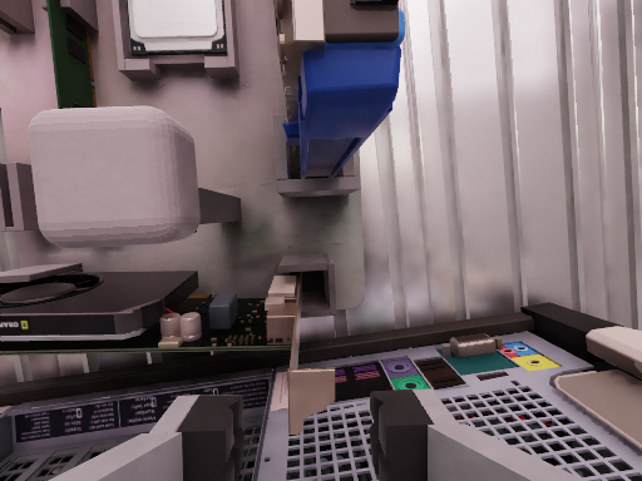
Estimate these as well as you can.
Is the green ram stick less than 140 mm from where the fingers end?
nope
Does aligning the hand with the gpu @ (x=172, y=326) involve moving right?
nope
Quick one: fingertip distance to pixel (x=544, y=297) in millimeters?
207 mm
